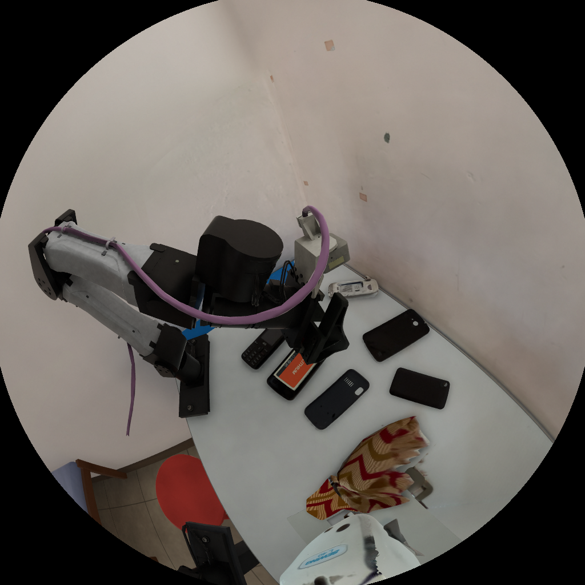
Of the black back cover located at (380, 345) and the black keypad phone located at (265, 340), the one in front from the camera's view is the black back cover.
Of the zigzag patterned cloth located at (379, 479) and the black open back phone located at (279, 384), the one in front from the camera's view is the zigzag patterned cloth.
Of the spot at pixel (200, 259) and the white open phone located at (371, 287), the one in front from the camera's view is the spot at pixel (200, 259).
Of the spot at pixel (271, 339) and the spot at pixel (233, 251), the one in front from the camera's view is the spot at pixel (233, 251).
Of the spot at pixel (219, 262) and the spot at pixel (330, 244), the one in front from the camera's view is the spot at pixel (219, 262).
